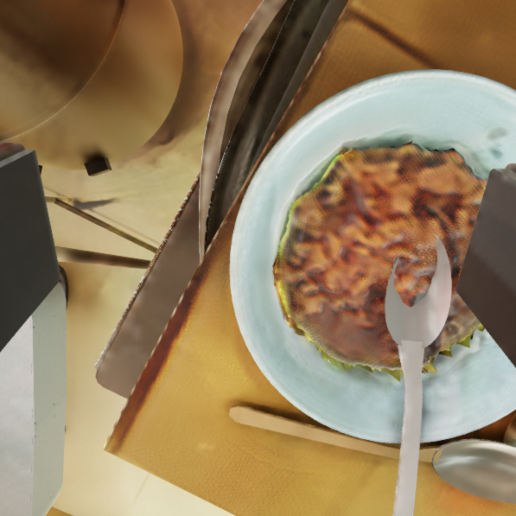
what's the side-to-side gap from the fingers to the spoon at (402, 327)
Reply in plain English.
75 mm to the right to line up with the spoon at (402, 327).
In end-effector terms, how much left/right and up/down until the tool tip points at the spot at (98, 369)? Use a full sentence.
Move 146 mm to the left and 225 mm down to align with the spot at (98, 369).
Which way, up or down in its own camera frame, should the end effector shift to point directly at the spoon at (402, 327)? Tell me briefly.
Go down.
lateral/vertical alignment correction for the spot at (444, 77)
Use a full sentence.
The move is 79 mm to the right and 20 mm up.
Along the tool's pointing axis, how far past the tip is the spoon at (402, 327)? Tell me briefly.
106 mm more.
